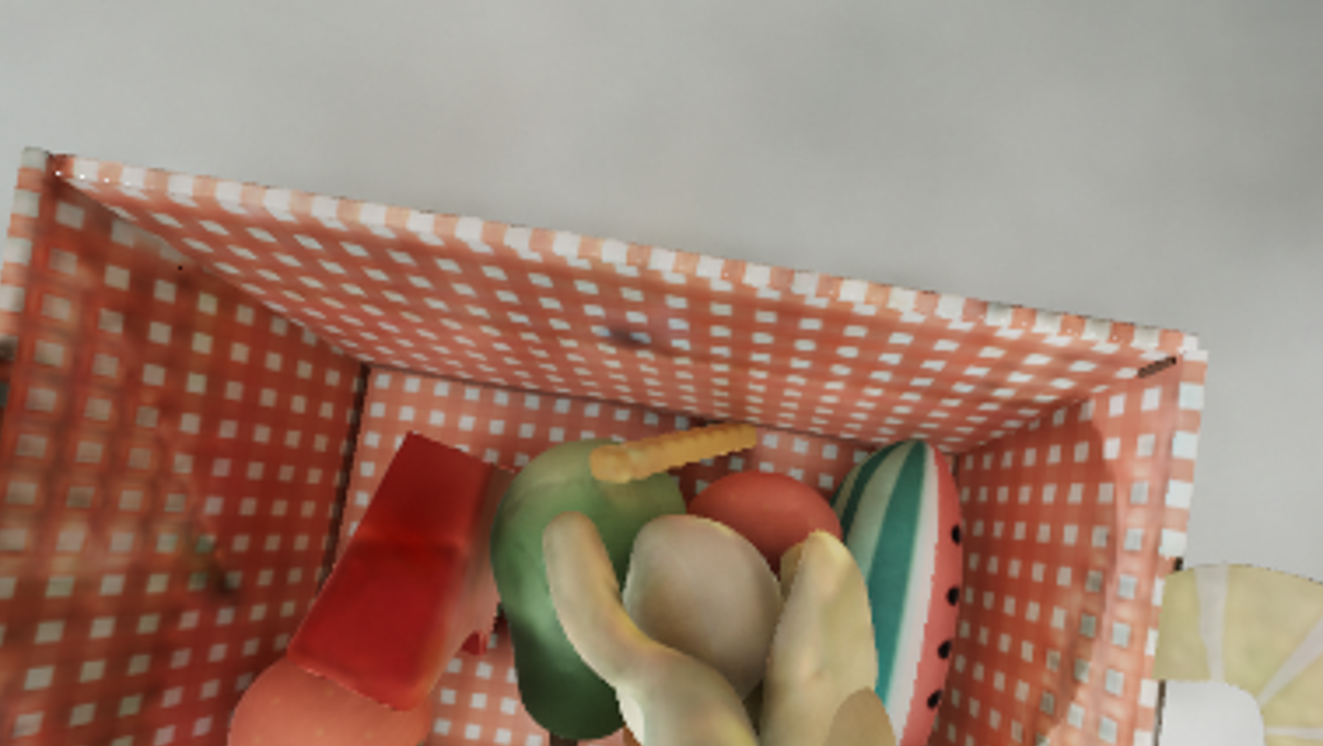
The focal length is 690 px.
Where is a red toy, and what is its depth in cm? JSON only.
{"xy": [418, 513], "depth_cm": 18.0}
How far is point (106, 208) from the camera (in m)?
0.17
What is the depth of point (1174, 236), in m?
0.25
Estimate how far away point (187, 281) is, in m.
0.18
